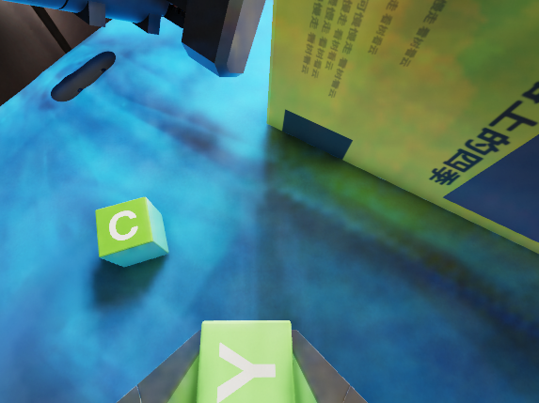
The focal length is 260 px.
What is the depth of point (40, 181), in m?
0.194
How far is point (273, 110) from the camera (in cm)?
19.9
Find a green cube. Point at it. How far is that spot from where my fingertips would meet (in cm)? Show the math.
Where the fingertips would meet: pixel (243, 342), depth ≈ 10.1 cm
Green cube: pixel (129, 234), depth ≈ 14.6 cm
Forward = object depth − fingertip depth = 14.6 − 10.1 = 4.5 cm
Right of the fingertips ≈ -6.7 cm
Down from the fingertips ≈ -3.8 cm
Total distance = √(forward² + right² + down²) = √(4.5² + (-6.7)² + (-3.8)²) = 8.9 cm
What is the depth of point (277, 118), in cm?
20.4
